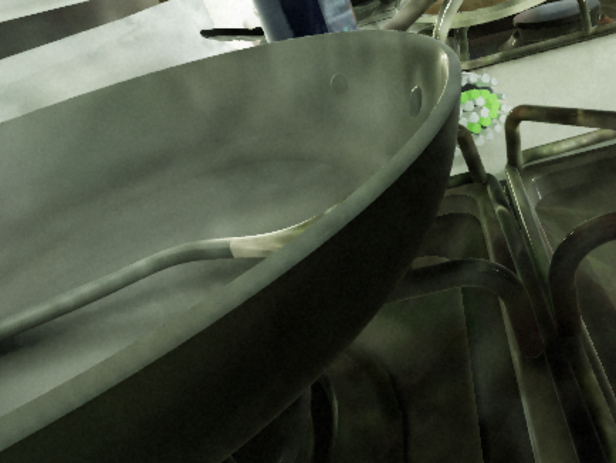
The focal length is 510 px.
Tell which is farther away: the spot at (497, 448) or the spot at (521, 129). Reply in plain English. I think the spot at (521, 129).
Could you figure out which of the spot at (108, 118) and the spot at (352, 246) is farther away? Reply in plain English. the spot at (108, 118)
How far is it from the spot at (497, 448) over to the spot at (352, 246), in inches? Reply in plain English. About 4.0 inches.
